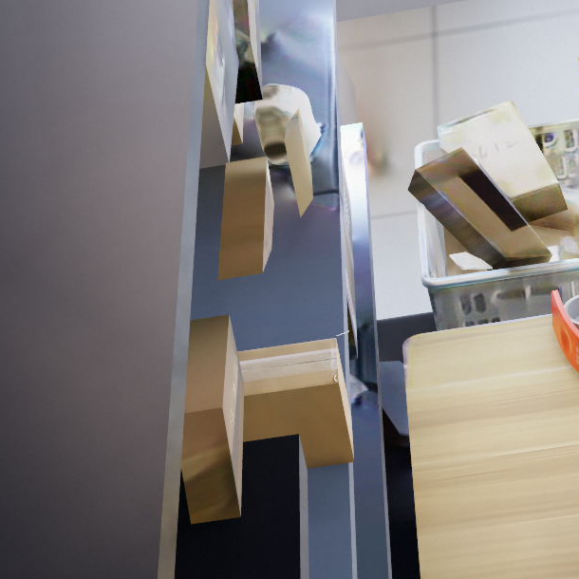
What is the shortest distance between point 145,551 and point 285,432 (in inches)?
58.04

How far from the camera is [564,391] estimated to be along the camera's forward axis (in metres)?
2.98

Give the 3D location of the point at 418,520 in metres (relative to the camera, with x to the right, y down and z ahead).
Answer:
(0.164, 0.294, 2.809)

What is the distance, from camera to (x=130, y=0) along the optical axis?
202.0 centimetres

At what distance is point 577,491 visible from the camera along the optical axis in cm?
280.1

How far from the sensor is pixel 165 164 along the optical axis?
1756 mm

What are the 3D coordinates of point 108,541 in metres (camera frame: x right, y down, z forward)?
(-0.113, 0.157, 1.372)

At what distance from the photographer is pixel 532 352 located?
10.054ft

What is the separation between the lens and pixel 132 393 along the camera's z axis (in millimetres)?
1501

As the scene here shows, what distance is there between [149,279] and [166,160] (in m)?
0.17

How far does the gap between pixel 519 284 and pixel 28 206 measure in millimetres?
1889

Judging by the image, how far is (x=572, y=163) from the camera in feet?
12.84

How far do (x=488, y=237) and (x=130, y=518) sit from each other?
7.307ft

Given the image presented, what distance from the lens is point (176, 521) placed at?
143.5 centimetres

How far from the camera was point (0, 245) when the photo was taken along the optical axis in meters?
1.70

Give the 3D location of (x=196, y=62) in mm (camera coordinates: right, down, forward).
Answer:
(-80, -196, 1916)
